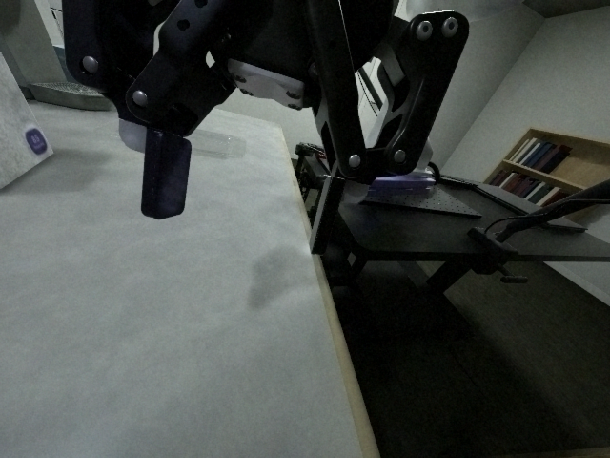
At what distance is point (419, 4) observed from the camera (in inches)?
14.79

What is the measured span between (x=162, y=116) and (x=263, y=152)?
442 millimetres

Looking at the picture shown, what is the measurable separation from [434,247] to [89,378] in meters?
0.453

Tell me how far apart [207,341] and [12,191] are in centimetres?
26.6

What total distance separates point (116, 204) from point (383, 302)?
0.959 metres

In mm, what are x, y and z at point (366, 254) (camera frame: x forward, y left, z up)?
(309, -102, -42)

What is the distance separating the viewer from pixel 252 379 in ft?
0.395

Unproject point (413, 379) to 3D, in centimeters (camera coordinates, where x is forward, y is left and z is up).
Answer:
(84.6, -49.1, -68.2)

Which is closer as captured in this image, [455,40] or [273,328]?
[455,40]

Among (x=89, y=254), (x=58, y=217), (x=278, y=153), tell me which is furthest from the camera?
(x=278, y=153)

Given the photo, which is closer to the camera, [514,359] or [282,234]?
[282,234]

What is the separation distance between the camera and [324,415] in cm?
11.5

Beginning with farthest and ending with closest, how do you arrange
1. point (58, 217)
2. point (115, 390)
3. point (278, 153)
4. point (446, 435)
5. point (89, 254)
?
point (446, 435) → point (278, 153) → point (58, 217) → point (89, 254) → point (115, 390)

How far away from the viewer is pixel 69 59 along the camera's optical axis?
0.213 feet

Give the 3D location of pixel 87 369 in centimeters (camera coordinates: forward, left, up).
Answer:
(10.6, 12.4, -8.0)

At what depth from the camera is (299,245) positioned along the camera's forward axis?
0.765 feet

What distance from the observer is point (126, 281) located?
0.149 metres

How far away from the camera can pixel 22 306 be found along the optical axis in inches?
4.75

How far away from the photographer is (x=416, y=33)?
0.223 feet

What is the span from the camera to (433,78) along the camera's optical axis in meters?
0.072

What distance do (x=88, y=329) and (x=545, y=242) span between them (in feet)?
3.080

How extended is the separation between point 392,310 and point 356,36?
38.44 inches
